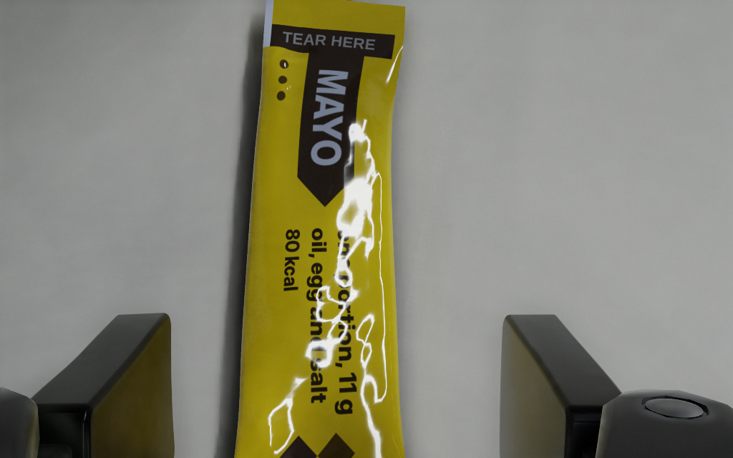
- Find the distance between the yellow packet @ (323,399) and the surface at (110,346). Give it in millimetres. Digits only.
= 54
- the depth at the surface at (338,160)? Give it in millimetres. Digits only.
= 167
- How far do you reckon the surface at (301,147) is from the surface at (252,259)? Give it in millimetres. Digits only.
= 25
